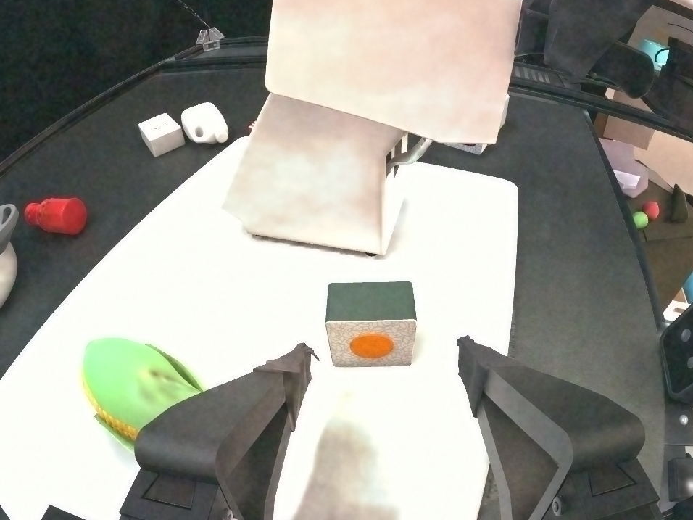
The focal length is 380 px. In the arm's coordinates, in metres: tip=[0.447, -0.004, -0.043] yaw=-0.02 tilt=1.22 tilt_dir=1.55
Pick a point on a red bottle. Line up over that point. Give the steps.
Red bottle: at (69, 223)
Spot straight below the gripper: (385, 388)
Gap right in the image ~ -0.252 m
Gap up in the image ~ 0.115 m
Image right, in the arm's axes = (cos(yaw), sin(yaw)) = (cos(-0.02), sin(-0.02)) = (1.000, -0.020)
Image up, in the arm's axes = (-sin(yaw), cos(yaw)) = (0.020, 1.000)
Move = gap right * image right + gap up * image up = -0.252 * (1.000, -0.020) + 0.115 * (0.020, 1.000) = (-0.250, 0.120) m
Goal = tip + move = (0.447, -0.004) + (-0.250, 0.120) = (0.197, 0.116) m
Length of the move = sqrt((-0.250)**2 + 0.120**2) = 0.277 m
Lined up before the move (within 0.02 m)? 0.277 >= 0.02, so no
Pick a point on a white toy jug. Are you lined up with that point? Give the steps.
White toy jug: at (209, 125)
Spot straight below the gripper: (385, 388)
Gap right in the image ~ -0.166 m
Gap up in the image ~ 0.257 m
Image right, in the arm's axes = (cos(yaw), sin(yaw)) = (cos(-0.02), sin(-0.02)) = (1.000, -0.020)
Image up, in the arm's axes = (-sin(yaw), cos(yaw)) = (0.020, 1.000)
Move = gap right * image right + gap up * image up = -0.166 * (1.000, -0.020) + 0.257 * (0.020, 1.000) = (-0.161, 0.260) m
Goal = tip + move = (0.447, -0.004) + (-0.161, 0.260) = (0.286, 0.256) m
Length of the move = sqrt((-0.161)**2 + 0.260**2) = 0.306 m
Lined up (within 0.02 m)? 0.306 >= 0.02, so no
